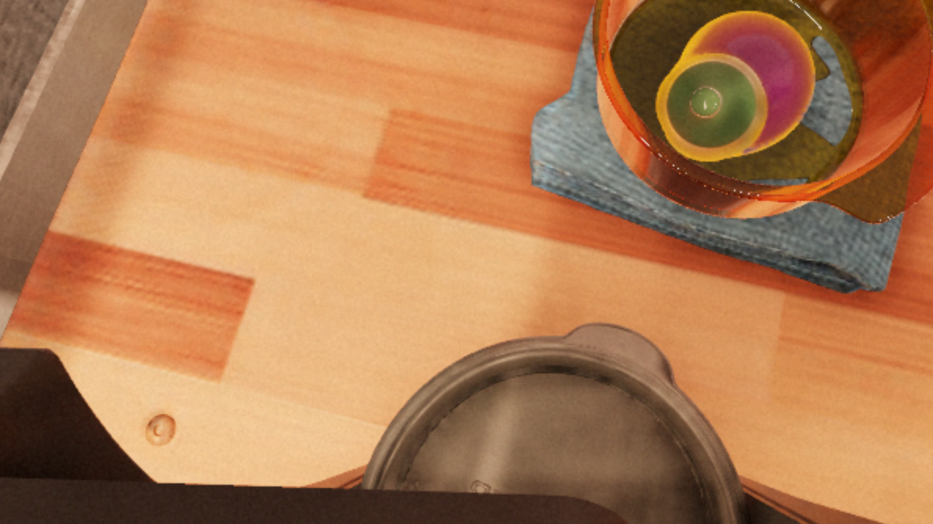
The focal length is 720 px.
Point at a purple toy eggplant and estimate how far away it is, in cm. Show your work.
Location: (767, 87)
Edges: (688, 43), (783, 137)
Span in pixels = √((783 - 688)² + (137 - 43)²) = 134 px
Actual span ≈ 3.3 cm
Depth = focal length · actual span / span in pixels = 720 · 3.3 / 134 = 17.7 cm
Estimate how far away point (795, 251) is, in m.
0.20
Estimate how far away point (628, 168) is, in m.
0.20
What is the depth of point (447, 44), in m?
0.23
